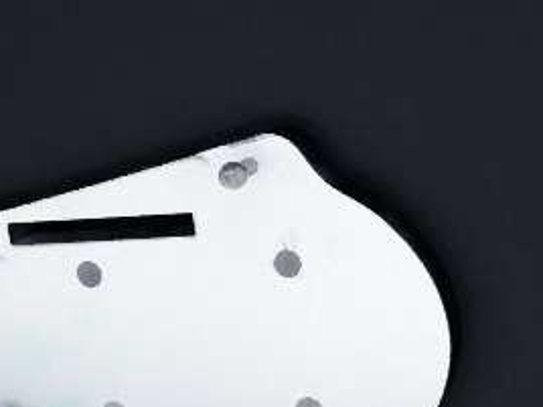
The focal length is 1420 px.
Looking through the camera, the white metal plate located at (234,335) is about 66.2cm away.
The distance between the camera and the point at (487,264) comes out to 63.1cm.
As the crow flies, the white metal plate located at (234,335) to the point at (495,75) is 17.0cm.
The point at (236,15) sits 64.6cm from the camera.
The depth of the point at (41,67) is 68.9cm.
